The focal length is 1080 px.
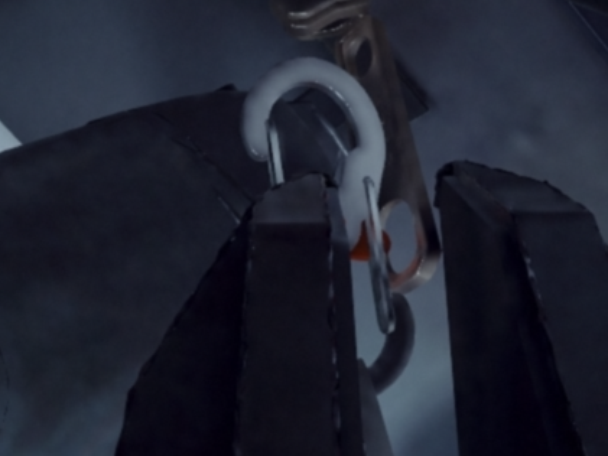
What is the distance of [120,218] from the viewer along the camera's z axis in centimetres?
30.7

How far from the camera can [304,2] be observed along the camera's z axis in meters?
0.118

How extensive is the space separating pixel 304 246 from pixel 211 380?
0.011 meters

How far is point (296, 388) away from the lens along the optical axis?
0.203 ft

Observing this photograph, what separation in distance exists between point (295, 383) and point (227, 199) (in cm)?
28.9

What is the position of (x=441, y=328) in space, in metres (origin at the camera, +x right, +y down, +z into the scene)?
(0.120, 0.088, 0.943)

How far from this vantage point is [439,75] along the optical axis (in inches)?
35.53

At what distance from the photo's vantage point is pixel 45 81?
0.883 meters

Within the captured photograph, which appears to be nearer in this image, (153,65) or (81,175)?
(81,175)

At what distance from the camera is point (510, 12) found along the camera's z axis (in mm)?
894

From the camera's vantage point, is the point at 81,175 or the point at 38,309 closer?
the point at 38,309

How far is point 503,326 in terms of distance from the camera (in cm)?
7.2

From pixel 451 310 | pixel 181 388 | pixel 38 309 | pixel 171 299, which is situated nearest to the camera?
pixel 181 388

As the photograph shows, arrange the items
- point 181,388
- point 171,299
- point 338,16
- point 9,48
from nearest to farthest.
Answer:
point 181,388 < point 338,16 < point 171,299 < point 9,48

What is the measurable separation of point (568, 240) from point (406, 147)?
0.040 metres

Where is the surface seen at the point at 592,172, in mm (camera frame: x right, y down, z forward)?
(246, -47, 920)

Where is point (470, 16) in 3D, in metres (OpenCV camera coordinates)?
(0.137, -0.175, 0.894)

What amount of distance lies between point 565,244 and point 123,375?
0.224 m

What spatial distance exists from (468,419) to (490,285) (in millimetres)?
15

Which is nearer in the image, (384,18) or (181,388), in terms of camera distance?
(181,388)

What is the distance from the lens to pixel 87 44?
878mm

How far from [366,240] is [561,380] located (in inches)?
1.95

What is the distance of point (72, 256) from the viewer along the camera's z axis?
28.9 centimetres
